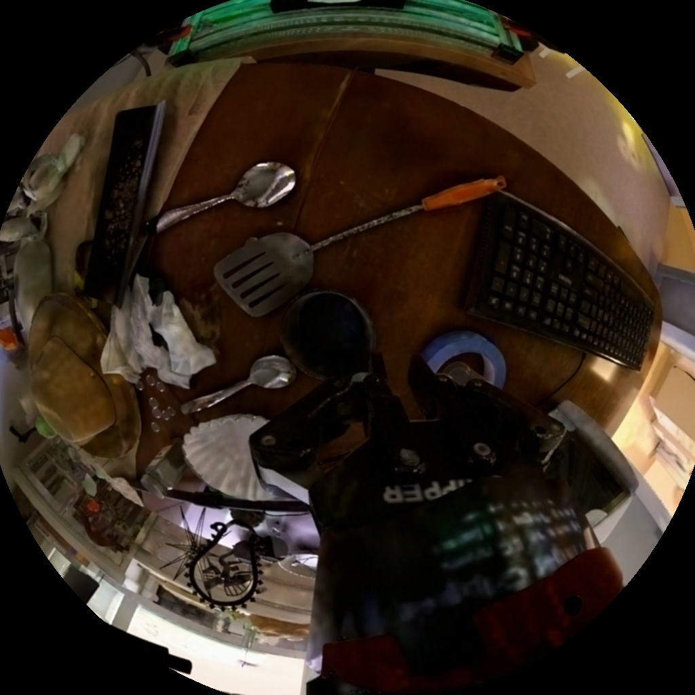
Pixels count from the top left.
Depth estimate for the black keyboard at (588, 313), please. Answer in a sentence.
The depth of the black keyboard at (588, 313) is 222 millimeters.
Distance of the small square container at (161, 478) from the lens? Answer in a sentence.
From the look of it, the small square container at (161, 478) is 264 millimeters from the camera.
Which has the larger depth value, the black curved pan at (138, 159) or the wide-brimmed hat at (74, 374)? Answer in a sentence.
As for the black curved pan at (138, 159) and the wide-brimmed hat at (74, 374), the farther away is the wide-brimmed hat.
